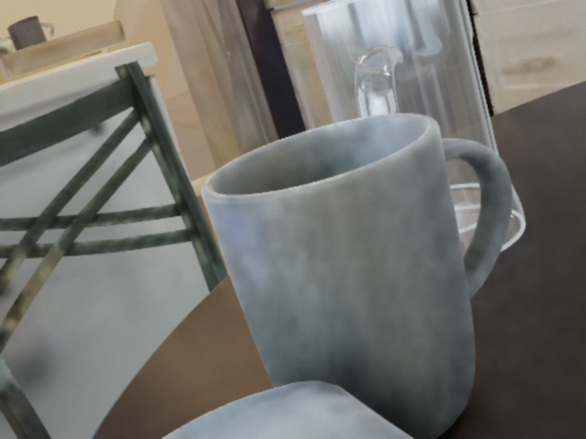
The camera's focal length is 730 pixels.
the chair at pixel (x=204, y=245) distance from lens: 1.170 metres
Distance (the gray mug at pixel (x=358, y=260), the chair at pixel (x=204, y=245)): 0.955 metres
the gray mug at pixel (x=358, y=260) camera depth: 0.229 metres
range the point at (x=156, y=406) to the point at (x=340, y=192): 0.183 metres
